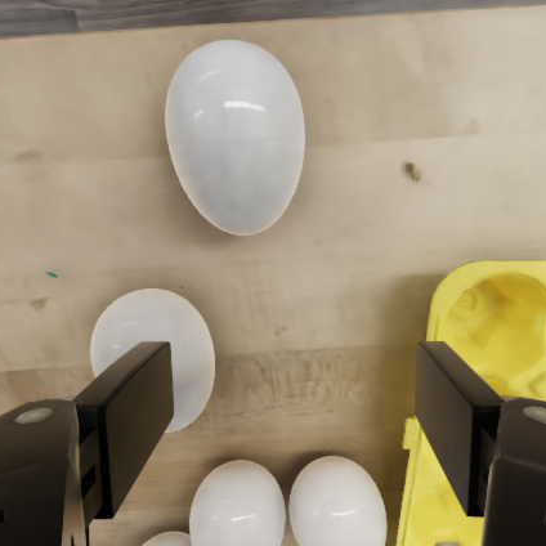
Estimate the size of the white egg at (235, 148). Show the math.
Real span ≈ 5.8 cm
Endpoints: (235, 40), (235, 234)
Apparent span = 234 - 40 = 194 px
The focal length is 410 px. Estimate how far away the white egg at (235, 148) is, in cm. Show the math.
Depth = focal length * real span / apparent span = 410 * 5.8 / 194 = 12.3 cm
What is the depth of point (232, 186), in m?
0.125
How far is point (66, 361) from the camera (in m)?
0.193
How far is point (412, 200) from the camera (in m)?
0.172
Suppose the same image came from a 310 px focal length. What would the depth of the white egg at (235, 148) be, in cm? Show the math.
Depth = focal length * real span / apparent span = 310 * 5.8 / 194 = 9.3 cm
